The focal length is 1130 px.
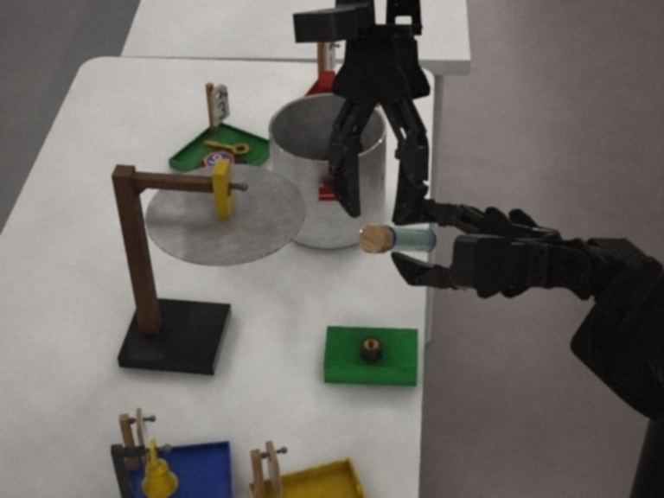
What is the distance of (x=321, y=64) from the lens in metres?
1.816

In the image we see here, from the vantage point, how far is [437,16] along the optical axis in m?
2.022

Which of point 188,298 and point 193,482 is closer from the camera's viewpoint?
point 193,482

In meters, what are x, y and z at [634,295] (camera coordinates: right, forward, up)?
(0.274, 1.024, -0.042)

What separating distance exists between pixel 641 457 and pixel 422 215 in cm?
53.0

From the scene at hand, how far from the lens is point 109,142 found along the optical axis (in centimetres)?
175.0

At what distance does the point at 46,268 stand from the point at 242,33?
0.655m

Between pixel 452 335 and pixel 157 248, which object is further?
pixel 452 335

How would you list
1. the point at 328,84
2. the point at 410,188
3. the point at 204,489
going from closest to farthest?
1. the point at 410,188
2. the point at 204,489
3. the point at 328,84

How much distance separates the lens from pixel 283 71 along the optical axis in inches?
74.53

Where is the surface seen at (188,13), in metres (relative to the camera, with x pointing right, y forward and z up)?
(-0.261, 2.049, 0.427)

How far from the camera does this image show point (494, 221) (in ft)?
3.647

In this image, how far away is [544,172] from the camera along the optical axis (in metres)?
2.885

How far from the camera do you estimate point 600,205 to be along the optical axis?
109.51 inches

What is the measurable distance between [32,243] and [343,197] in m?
0.581

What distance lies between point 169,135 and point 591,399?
42.35 inches

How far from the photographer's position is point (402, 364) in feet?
4.398
